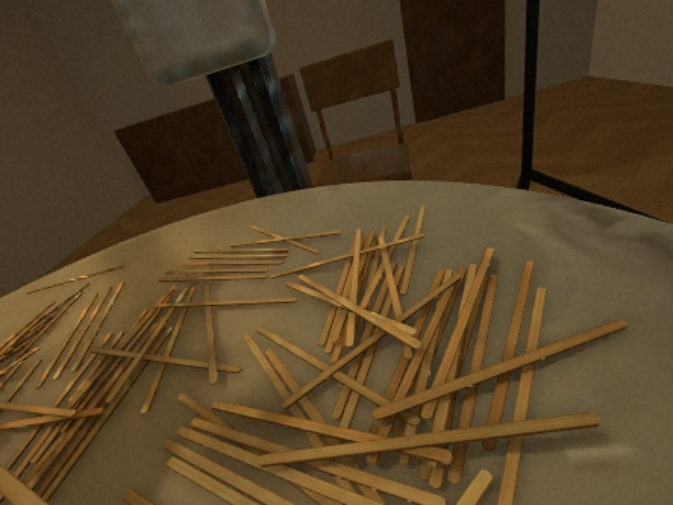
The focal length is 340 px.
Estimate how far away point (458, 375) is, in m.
0.164
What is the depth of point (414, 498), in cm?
12.7
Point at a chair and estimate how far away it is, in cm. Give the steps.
Position in the image: (364, 75)
Opposite edges: (318, 119), (398, 110)
Apparent span = sqrt((398 - 318)**2 + (119 - 110)**2) = 81 px
Real span ~ 33.9 cm
Depth = focal length * real span / apparent span = 340 * 33.9 / 81 = 142.3 cm
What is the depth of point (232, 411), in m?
0.183
